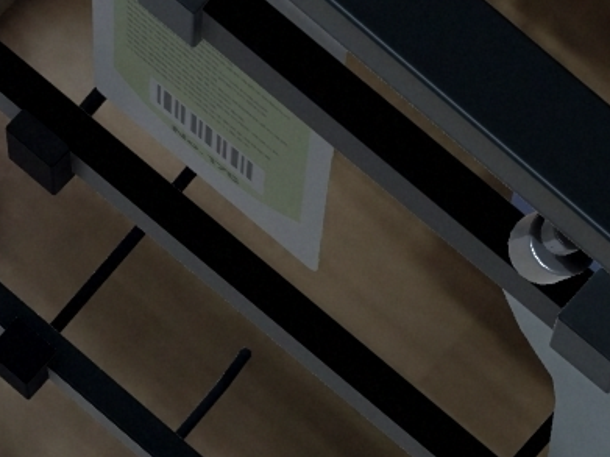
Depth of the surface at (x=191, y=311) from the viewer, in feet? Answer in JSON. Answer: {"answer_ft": 7.9}
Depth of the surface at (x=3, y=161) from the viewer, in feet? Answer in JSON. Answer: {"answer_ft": 8.0}
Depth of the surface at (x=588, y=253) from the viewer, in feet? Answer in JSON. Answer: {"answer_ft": 2.8}
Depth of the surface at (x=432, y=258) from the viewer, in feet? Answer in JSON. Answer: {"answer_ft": 8.0}
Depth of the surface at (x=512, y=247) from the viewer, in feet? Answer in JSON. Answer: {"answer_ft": 2.9}
